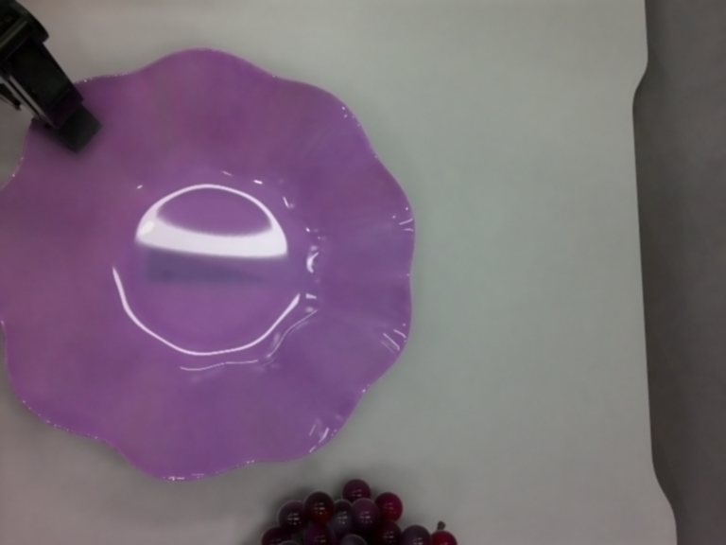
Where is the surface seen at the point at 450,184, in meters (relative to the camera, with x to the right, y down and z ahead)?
(0.065, -0.066, 0.434)

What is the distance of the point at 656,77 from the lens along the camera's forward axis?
53.3cm

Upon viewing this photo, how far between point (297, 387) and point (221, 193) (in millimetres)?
125

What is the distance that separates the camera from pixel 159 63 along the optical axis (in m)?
0.289

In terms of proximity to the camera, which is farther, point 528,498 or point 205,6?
point 528,498

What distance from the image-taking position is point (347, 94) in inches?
16.03

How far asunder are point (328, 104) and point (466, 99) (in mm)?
159

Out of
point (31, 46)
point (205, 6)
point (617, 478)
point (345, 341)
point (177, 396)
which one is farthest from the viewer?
point (617, 478)

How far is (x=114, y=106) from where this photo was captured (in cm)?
29.1

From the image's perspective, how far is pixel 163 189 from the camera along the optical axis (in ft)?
1.113

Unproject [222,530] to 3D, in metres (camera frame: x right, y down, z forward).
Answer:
(-0.082, 0.151, 0.341)

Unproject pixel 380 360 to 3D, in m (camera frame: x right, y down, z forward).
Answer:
(0.010, 0.050, 0.335)

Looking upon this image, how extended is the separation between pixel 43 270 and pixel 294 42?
0.218m

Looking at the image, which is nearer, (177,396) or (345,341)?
(177,396)

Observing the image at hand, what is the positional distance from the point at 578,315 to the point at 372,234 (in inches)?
8.35

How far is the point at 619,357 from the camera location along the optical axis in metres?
0.482

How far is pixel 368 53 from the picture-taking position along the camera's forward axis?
0.418 metres

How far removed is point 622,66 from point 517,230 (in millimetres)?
201

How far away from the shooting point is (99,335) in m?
0.315

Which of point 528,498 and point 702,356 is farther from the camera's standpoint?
point 702,356

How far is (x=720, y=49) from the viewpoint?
1.585ft

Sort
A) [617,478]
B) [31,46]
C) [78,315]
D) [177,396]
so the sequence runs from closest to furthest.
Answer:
[31,46] < [78,315] < [177,396] < [617,478]

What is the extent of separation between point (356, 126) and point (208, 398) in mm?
175
